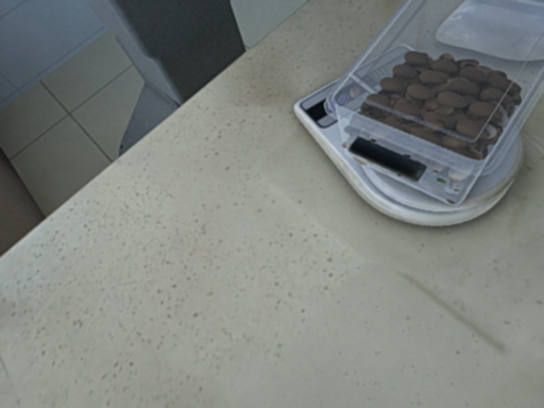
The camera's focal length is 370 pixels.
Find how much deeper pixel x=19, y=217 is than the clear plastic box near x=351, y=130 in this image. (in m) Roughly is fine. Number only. 0.96
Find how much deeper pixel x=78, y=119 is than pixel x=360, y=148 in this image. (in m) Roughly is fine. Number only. 1.44
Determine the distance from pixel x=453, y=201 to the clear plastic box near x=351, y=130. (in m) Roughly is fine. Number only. 0.10
